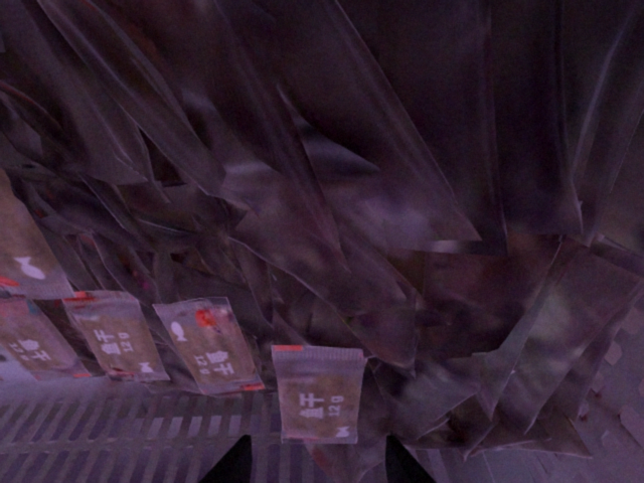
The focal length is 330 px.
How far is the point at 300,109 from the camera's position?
0.082 m

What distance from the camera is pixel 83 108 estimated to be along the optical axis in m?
0.093

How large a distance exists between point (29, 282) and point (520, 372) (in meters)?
0.194

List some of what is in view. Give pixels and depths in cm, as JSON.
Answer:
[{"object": "brown snack", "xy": [125, 343], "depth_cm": 17.9}]

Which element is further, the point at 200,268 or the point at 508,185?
the point at 200,268

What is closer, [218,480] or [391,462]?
[218,480]

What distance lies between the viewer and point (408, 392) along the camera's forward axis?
0.511 feet

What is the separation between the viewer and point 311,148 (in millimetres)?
85

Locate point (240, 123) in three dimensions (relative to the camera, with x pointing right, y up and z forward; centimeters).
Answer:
(-1.9, 2.8, 7.8)

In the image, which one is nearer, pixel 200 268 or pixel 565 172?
pixel 565 172

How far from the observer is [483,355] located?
0.125 metres

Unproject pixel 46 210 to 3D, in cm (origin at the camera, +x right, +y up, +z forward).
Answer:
(-10.4, 1.2, 12.3)

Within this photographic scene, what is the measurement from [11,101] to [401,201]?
105 mm

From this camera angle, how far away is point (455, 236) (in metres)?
0.085

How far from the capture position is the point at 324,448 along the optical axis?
17.6cm

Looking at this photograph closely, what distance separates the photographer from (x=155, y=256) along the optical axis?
144 mm
